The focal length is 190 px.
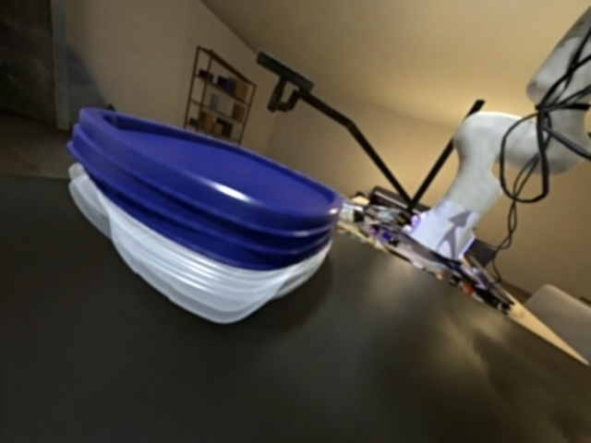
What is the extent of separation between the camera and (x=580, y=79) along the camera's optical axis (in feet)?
1.250

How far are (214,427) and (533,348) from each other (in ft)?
1.491

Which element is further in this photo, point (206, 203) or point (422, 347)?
point (422, 347)

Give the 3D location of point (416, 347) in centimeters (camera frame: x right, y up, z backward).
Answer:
(12.1, -12.5, -18.6)

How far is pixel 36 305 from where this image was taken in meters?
0.100

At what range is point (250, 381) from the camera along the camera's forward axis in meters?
0.107

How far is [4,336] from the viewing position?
8.6 centimetres

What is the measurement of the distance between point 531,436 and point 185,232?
0.962 ft

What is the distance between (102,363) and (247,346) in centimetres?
7.1

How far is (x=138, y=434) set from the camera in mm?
76

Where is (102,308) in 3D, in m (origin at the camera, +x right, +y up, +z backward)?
(-0.114, -0.052, -0.111)

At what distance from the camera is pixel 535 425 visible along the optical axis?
6.19 inches

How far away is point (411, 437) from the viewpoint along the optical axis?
0.114m

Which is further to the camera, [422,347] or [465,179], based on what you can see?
[465,179]

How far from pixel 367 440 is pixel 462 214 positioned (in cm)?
60.6

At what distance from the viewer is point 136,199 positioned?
8.1 centimetres

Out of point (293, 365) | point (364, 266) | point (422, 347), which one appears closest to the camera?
point (293, 365)

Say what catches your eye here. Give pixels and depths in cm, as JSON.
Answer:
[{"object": "blue-lidded container", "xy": [161, 175], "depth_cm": 7.8}]
